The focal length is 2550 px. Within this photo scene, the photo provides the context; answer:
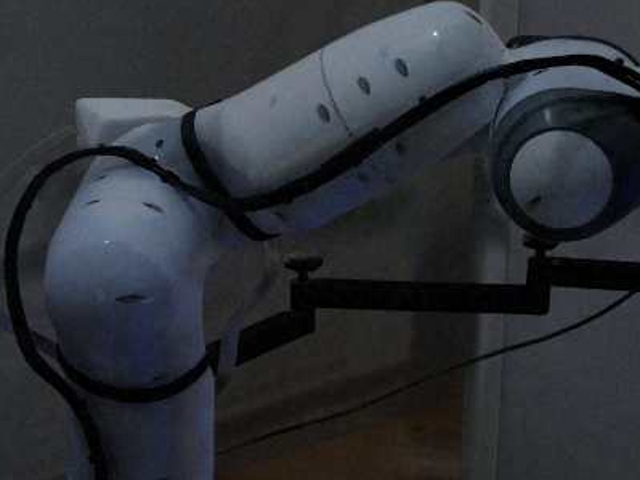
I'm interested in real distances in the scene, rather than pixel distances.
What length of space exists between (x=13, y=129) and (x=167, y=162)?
159.7 centimetres

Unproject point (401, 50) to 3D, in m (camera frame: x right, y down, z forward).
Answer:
(0.055, -0.128, 1.727)

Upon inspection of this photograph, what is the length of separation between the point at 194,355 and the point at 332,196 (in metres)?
0.16

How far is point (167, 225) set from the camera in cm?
176.5

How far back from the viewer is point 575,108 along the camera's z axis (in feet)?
5.46

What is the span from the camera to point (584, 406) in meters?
3.10

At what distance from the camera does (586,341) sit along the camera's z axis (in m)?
3.07

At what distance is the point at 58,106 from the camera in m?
3.43

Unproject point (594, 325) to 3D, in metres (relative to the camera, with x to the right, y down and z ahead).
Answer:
(0.328, 0.102, 3.058)

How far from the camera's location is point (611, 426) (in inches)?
122.07

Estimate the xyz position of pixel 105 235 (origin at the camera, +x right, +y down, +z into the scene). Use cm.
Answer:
(-14.7, -0.3, 173.6)

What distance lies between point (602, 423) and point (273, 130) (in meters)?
1.43

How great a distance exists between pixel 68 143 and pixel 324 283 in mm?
1199

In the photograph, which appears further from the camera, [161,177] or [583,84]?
[161,177]

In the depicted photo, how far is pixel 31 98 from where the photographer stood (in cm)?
339.9

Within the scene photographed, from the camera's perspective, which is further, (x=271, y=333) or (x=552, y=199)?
(x=271, y=333)

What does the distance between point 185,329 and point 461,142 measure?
0.769ft

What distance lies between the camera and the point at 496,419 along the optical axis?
10.341ft

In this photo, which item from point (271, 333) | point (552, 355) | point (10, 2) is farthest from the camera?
point (10, 2)

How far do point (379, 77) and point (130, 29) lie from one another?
1762 mm

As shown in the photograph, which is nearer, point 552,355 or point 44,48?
point 552,355

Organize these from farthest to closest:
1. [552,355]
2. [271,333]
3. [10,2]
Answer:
[10,2] > [552,355] > [271,333]

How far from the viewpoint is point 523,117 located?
1672 mm
